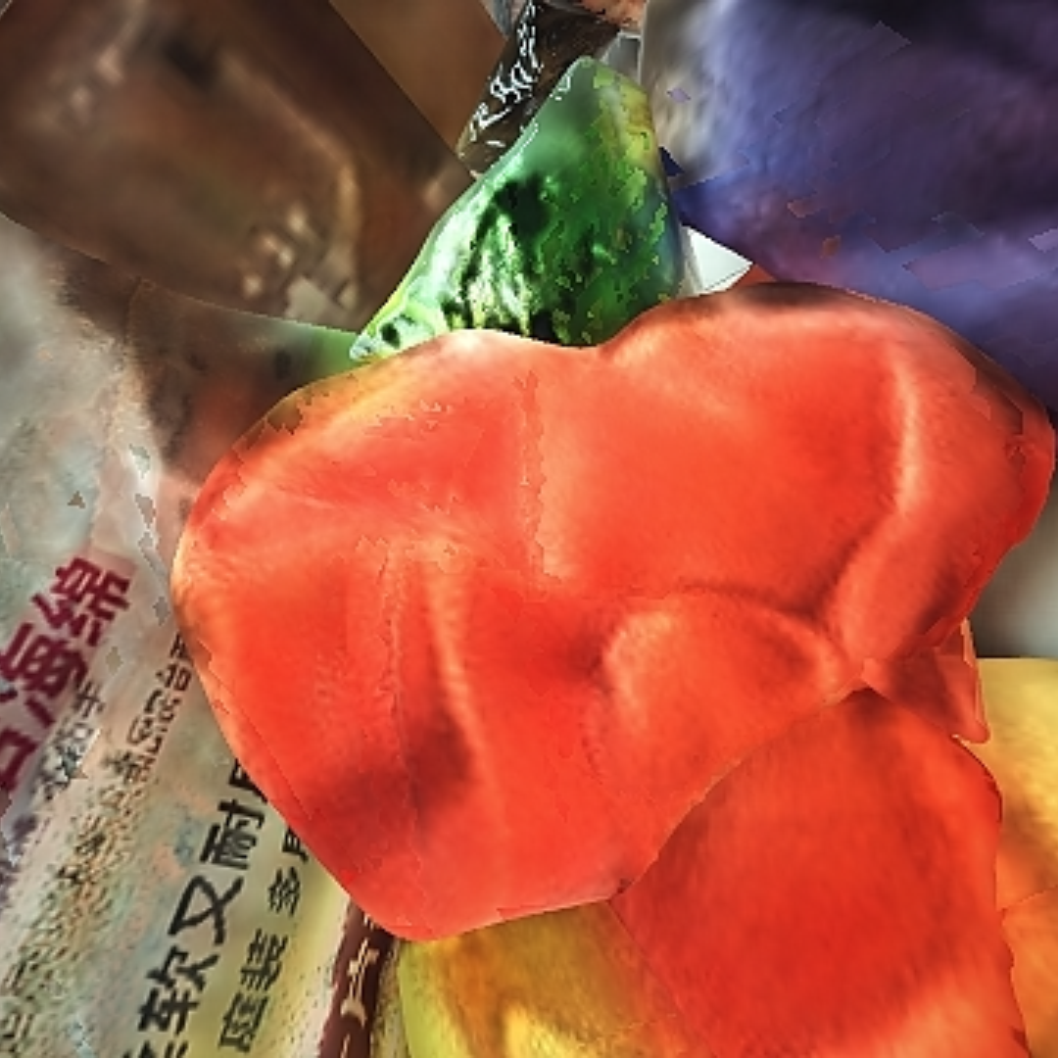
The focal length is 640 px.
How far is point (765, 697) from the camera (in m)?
0.14
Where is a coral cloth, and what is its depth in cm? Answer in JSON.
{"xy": [762, 524], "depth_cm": 14.8}
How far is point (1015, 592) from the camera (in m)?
0.15
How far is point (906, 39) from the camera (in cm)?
14.9
